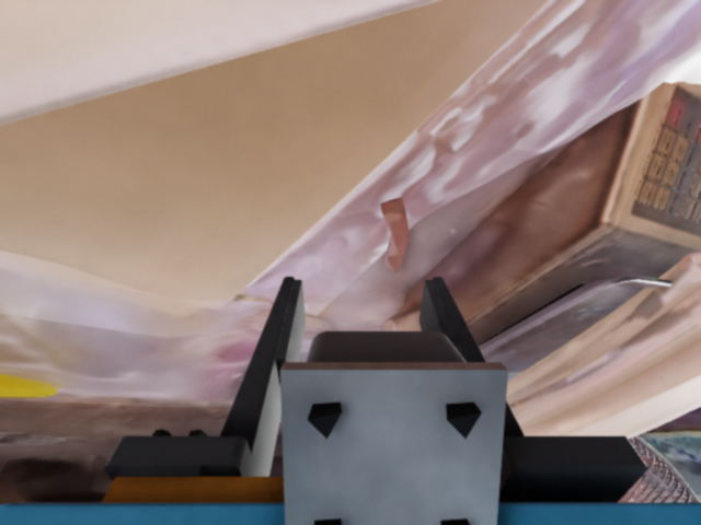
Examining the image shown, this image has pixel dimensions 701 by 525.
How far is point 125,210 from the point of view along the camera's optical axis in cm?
21.7

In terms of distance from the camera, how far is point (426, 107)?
189mm

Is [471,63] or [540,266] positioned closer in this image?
[471,63]

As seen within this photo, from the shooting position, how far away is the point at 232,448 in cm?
7.0

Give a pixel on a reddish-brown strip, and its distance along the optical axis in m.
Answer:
(394, 209), 0.259 m

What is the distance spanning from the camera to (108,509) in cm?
5.7

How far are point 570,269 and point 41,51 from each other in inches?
11.45

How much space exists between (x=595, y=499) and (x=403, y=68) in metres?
0.183

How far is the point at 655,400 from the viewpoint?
0.246 metres

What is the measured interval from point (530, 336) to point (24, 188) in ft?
1.246

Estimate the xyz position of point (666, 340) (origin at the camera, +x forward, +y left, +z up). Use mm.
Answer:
(220, -207, -51)

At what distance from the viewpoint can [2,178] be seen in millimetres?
183

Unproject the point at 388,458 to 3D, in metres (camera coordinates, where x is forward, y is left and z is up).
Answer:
(0.041, -0.005, -0.024)

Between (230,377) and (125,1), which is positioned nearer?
(125,1)

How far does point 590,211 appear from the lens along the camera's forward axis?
212 millimetres

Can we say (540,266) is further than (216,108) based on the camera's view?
Yes

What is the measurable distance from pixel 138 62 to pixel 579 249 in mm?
253

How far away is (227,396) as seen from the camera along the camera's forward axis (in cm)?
59.9
